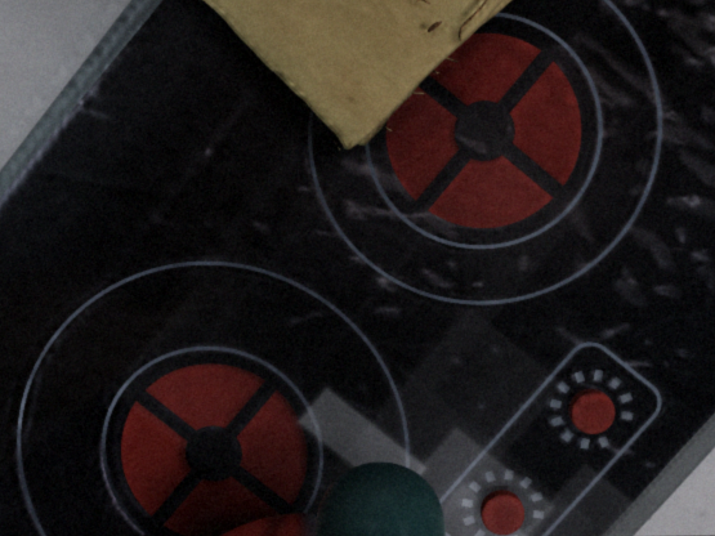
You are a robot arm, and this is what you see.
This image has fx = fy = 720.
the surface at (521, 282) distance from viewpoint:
19.0 centimeters
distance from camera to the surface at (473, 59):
18.1 centimeters
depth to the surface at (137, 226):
19.1 centimeters
